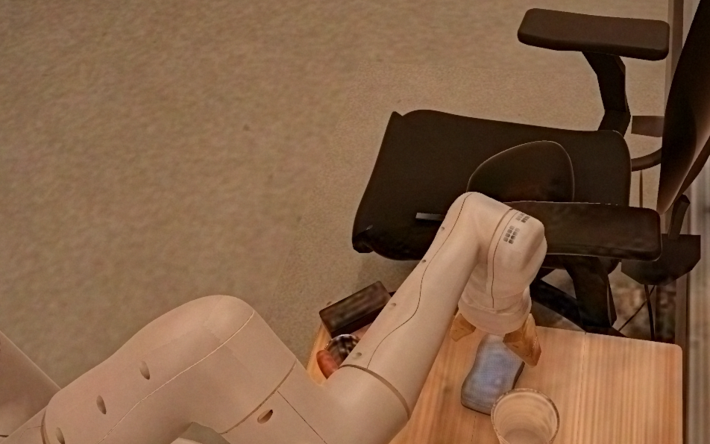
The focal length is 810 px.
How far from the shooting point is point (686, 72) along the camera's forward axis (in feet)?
4.643

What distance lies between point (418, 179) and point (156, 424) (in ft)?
3.043

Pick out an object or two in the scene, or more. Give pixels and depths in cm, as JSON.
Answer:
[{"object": "whitish cup", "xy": [535, 424], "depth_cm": 120.1}]

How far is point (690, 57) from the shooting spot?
1.395m

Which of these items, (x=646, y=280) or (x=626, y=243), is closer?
(x=626, y=243)

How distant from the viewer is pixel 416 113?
5.585 feet

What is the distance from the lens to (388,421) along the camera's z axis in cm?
79.8

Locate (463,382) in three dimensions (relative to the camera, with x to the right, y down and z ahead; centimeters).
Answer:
(17.0, 25.1, 126.3)

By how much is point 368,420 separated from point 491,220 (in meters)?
0.310

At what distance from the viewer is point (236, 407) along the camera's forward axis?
2.408 feet

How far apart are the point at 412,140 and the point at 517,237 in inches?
28.80

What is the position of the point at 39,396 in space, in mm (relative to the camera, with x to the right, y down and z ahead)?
(-401, 222, 1028)

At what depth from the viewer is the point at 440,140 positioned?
1.648m

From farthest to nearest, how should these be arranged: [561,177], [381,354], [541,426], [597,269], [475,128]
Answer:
[475,128] → [561,177] → [597,269] → [541,426] → [381,354]

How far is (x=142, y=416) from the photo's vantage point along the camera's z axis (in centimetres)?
75.4

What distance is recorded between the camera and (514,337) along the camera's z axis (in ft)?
3.701

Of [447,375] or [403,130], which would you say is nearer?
[447,375]

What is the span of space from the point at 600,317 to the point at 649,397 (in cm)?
16.6
